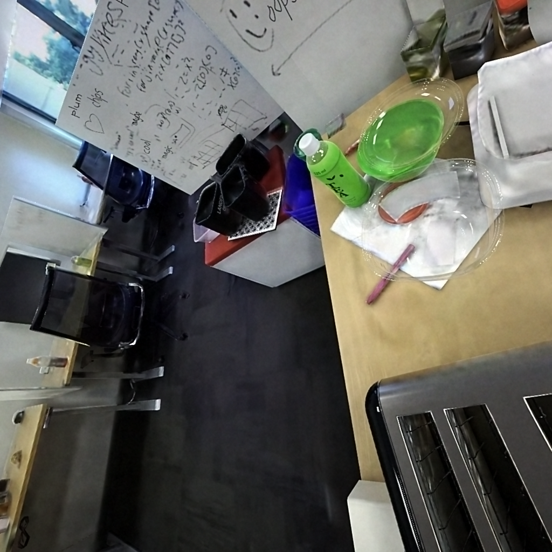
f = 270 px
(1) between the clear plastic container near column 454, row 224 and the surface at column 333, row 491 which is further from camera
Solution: The surface at column 333, row 491 lies farther out.
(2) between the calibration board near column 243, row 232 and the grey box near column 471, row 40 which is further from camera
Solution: The calibration board lies farther out.
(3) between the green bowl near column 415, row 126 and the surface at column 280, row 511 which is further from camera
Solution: The surface at column 280, row 511 lies farther out.
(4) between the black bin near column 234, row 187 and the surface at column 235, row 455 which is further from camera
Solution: The surface at column 235, row 455 lies farther out.
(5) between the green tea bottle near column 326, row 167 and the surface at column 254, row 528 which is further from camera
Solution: The surface at column 254, row 528 lies farther out.
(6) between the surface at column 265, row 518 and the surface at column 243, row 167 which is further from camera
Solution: The surface at column 265, row 518 lies farther out.
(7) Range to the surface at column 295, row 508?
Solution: About 1.293 m from the camera.
